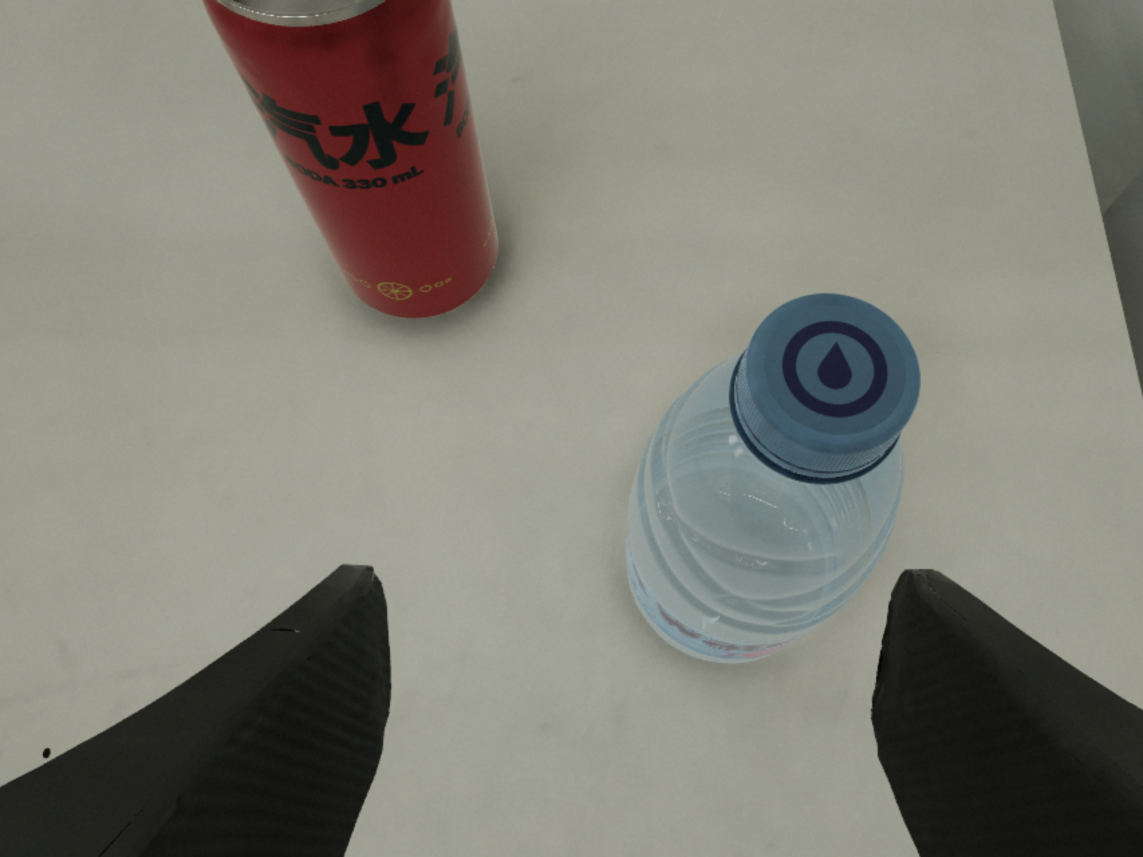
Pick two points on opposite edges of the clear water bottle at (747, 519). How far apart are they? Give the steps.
Real span ≈ 5.8 cm
Opposite edges: (640, 460), (864, 583)
Span in the image = √((864 − 640)² + (583 − 460)²) = 256 px
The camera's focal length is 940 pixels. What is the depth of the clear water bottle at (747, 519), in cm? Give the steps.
Distance from the camera = focal length × real span ÷ span in the image = 940 × 5.8 ÷ 256 = 21.3 cm
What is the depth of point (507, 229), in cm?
35.8
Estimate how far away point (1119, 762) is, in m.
0.072
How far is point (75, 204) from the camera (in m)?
0.357
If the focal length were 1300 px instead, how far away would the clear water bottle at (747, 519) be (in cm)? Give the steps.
Distance from the camera = focal length × real span ÷ span in the image = 1300 × 5.8 ÷ 256 = 29.5 cm
